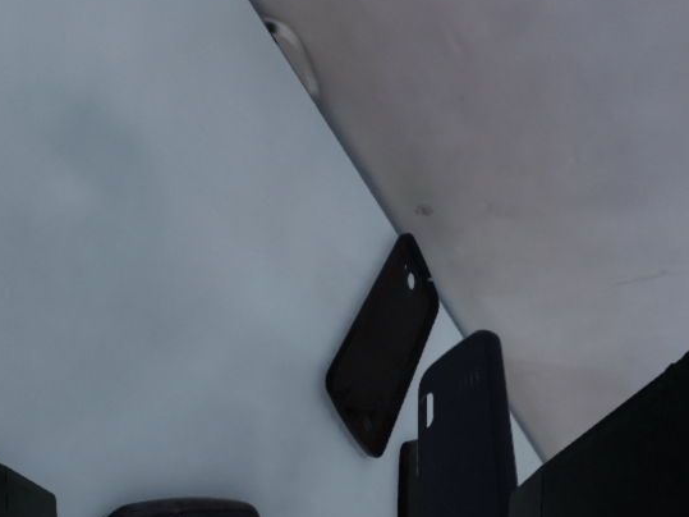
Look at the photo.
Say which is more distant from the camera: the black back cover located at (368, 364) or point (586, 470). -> The black back cover located at (368, 364) sits farther back.
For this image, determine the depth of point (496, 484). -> About 16.1 centimetres from the camera.
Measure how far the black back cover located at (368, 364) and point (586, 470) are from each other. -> roughly 22.4 centimetres
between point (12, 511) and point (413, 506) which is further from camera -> I think point (413, 506).
